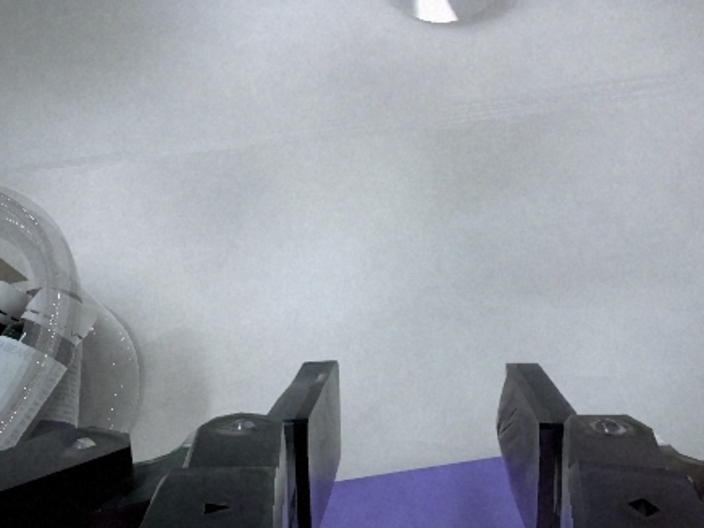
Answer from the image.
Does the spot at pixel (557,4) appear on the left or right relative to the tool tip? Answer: Right, as far as I can tell.
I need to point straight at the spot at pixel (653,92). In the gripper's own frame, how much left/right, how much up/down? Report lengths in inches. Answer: Go 4.4in to the right and 3.5in up.
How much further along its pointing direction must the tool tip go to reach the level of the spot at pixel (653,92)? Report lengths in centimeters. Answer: It's 18.0cm.
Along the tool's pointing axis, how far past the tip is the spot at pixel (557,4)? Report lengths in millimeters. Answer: The spot at pixel (557,4): 221mm.
